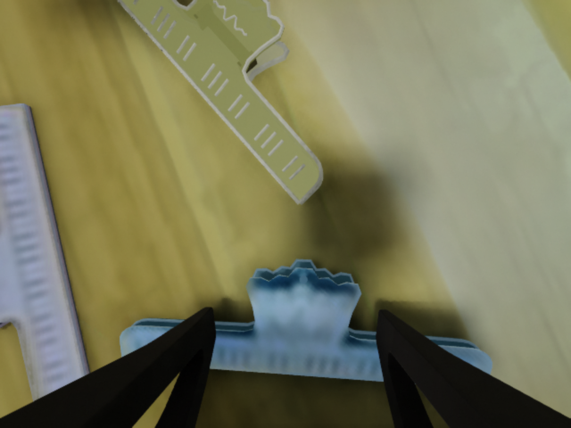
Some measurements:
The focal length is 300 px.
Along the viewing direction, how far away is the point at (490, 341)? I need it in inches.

4.7 inches.

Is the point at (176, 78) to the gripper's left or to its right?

Left.

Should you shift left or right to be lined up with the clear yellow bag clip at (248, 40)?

Left.

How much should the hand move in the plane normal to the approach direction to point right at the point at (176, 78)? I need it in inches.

2.2 inches left; 3.4 inches up.

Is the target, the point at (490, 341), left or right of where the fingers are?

Right.

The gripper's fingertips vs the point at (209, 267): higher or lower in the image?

Lower.

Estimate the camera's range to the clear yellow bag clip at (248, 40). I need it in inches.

4.6 inches.

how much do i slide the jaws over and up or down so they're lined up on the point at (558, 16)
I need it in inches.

4.3 inches right; 4.4 inches up.

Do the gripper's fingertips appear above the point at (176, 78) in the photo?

No.

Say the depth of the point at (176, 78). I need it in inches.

5.2 inches.

